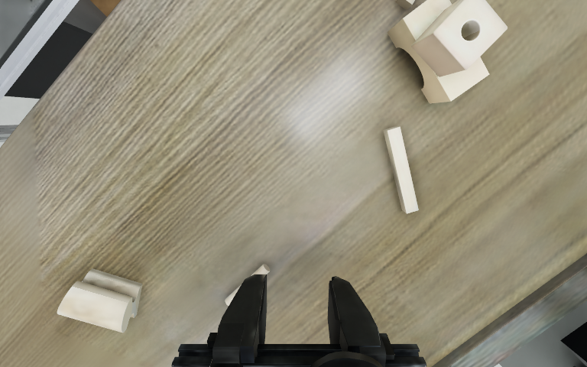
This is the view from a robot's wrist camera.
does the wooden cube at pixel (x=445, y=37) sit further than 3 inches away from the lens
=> Yes
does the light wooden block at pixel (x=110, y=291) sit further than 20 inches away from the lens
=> No
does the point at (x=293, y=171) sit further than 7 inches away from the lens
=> Yes
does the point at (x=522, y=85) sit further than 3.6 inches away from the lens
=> Yes
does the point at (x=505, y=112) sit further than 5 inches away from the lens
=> Yes
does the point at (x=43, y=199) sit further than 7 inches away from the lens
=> Yes
